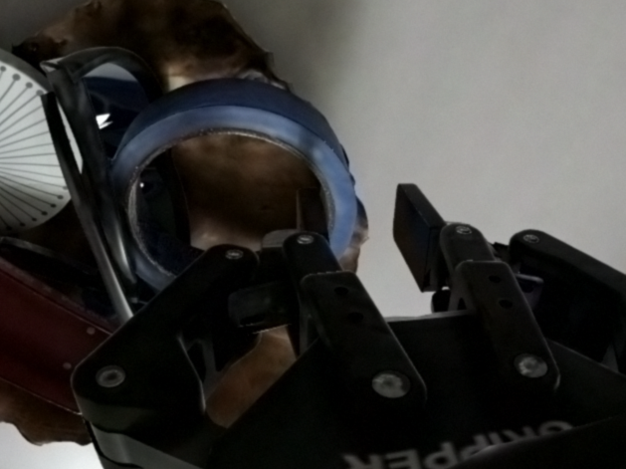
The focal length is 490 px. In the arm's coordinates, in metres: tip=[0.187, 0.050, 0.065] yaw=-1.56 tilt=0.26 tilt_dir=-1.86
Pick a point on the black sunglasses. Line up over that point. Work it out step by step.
Black sunglasses: pixel (112, 74)
Spot straight below the gripper: (347, 200)
Error right in the image ≈ -0.079 m
Error up in the image ≈ 0.046 m
Image right, in the arm's axes = (cos(yaw), sin(yaw)) = (cos(-1.56), sin(-1.56)) = (0.011, -1.000)
Image up, in the arm's axes = (-sin(yaw), cos(yaw)) = (1.000, 0.011)
Move = error right * image right + error up * image up = -0.079 * (0.011, -1.000) + 0.046 * (1.000, 0.011) = (0.045, 0.080) m
New position = tip + move = (0.187, 0.050) + (0.045, 0.080) = (0.232, 0.130) m
Length of the move = sqrt(0.045^2 + 0.080^2) = 0.092 m
Lined up before moving (within 0.02 m)? 0.092 >= 0.02, so no
